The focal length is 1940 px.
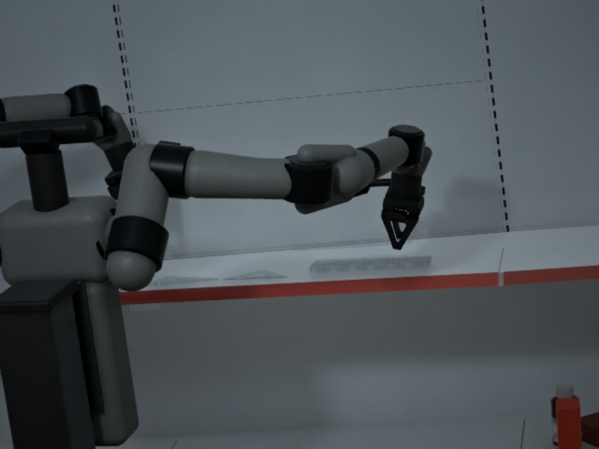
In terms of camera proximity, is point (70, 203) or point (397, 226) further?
point (397, 226)

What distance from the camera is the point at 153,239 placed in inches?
122.87

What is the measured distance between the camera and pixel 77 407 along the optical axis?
3.13m

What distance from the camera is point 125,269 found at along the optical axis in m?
3.10

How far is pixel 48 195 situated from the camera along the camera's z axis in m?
3.17

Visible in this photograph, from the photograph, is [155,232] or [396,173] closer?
[155,232]

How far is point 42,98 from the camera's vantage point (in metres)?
3.50

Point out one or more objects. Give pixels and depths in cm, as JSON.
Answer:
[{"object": "ruler", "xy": [318, 262], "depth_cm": 362.9}, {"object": "clear set square", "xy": [205, 279], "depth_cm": 362.6}, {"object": "red box", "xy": [572, 436], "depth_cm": 354.5}]

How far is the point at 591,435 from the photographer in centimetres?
362.7

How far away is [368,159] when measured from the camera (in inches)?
127.75

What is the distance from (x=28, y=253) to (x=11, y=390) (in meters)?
0.23

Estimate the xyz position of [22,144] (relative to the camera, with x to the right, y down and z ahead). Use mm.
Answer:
(-449, -130, 3151)

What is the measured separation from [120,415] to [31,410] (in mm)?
182

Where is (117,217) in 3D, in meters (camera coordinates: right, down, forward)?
(-0.296, -0.011, 3.153)

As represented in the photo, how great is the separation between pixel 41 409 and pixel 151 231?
333 millimetres

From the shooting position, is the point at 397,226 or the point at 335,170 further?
the point at 397,226

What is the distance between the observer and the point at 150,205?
3148 millimetres

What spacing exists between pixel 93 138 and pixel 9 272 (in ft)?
0.87
